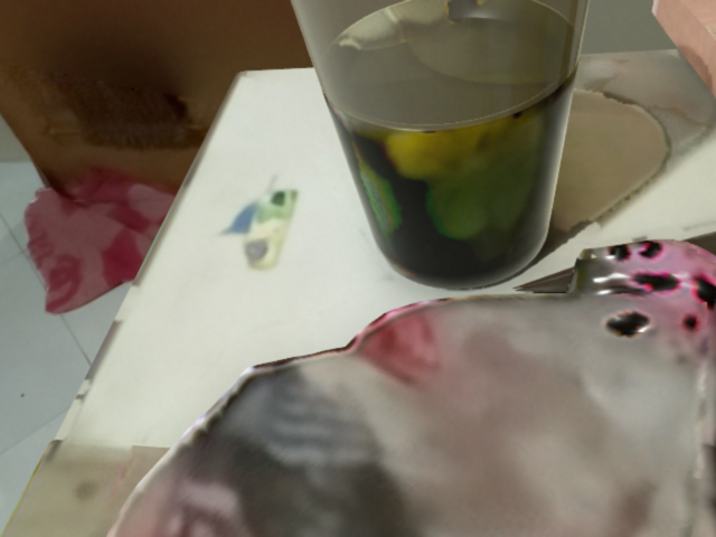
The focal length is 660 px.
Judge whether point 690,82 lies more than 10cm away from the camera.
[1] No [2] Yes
2
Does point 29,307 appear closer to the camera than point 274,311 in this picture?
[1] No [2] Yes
1
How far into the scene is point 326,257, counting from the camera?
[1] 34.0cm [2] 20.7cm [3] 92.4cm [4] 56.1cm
2
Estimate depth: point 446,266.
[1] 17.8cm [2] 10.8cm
1
